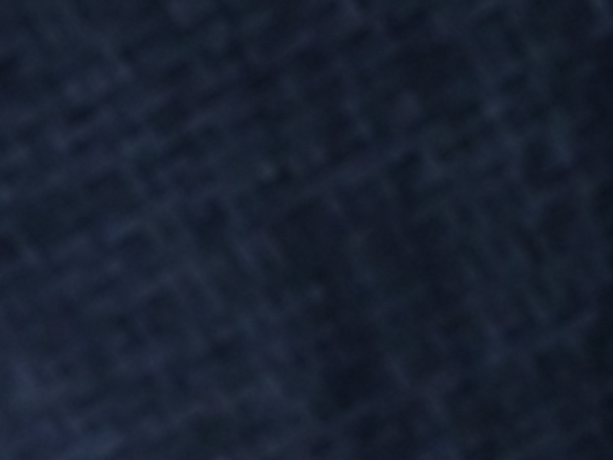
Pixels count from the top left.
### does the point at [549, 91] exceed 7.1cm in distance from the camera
Yep

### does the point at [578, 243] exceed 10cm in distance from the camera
Yep

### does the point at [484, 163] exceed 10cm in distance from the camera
Yep

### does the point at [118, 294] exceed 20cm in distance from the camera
Nope

